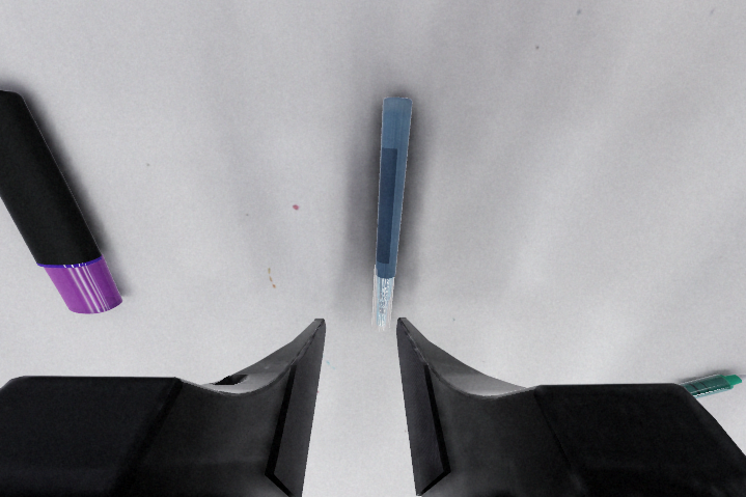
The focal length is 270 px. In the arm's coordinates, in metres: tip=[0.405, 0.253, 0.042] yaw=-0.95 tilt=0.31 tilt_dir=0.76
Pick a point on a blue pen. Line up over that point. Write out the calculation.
Blue pen: at (401, 120)
Where the gripper would land: (363, 293)
Gap right in the image ~ 0.015 m
Gap up in the image ~ 0.089 m
Image right, in the arm's axes = (cos(yaw), sin(yaw)) = (cos(-0.95), sin(-0.95)) = (0.582, -0.813)
Image up, in the arm's axes = (-sin(yaw), cos(yaw)) = (0.813, 0.582)
Move = gap right * image right + gap up * image up = 0.015 * (0.582, -0.813) + 0.089 * (0.813, 0.582) = (0.081, 0.040) m
Target = tip + move = (0.405, 0.253) + (0.081, 0.040) = (0.486, 0.293) m
Length of the move = sqrt(0.081**2 + 0.040**2) = 0.090 m
Lined up before the move (within 0.02 m)? 0.090 >= 0.02, so no
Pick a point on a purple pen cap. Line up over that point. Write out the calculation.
Purple pen cap: at (92, 279)
Where the gripper would land: (363, 293)
Gap right in the image ~ -0.140 m
Gap up in the image ~ 0.013 m
Image right, in the arm's axes = (cos(yaw), sin(yaw)) = (cos(-0.95), sin(-0.95)) = (0.582, -0.813)
Image up, in the arm's axes = (-sin(yaw), cos(yaw)) = (0.813, 0.582)
Move = gap right * image right + gap up * image up = -0.140 * (0.582, -0.813) + 0.013 * (0.813, 0.582) = (-0.071, 0.121) m
Target = tip + move = (0.405, 0.253) + (-0.071, 0.121) = (0.334, 0.374) m
Length of the move = sqrt((-0.071)**2 + 0.121**2) = 0.140 m
Lined up before the move (within 0.02 m)? 0.140 >= 0.02, so no
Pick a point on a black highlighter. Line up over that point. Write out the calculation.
Black highlighter: at (36, 181)
Where the gripper would land: (363, 293)
Gap right in the image ~ -0.141 m
Gap up in the image ~ 0.062 m
Image right, in the arm's axes = (cos(yaw), sin(yaw)) = (cos(-0.95), sin(-0.95)) = (0.582, -0.813)
Image up, in the arm's axes = (-sin(yaw), cos(yaw)) = (0.813, 0.582)
Move = gap right * image right + gap up * image up = -0.141 * (0.582, -0.813) + 0.062 * (0.813, 0.582) = (-0.032, 0.151) m
Target = tip + move = (0.405, 0.253) + (-0.032, 0.151) = (0.373, 0.404) m
Length of the move = sqrt((-0.032)**2 + 0.151**2) = 0.154 m
Lined up before the move (within 0.02 m)? 0.154 >= 0.02, so no
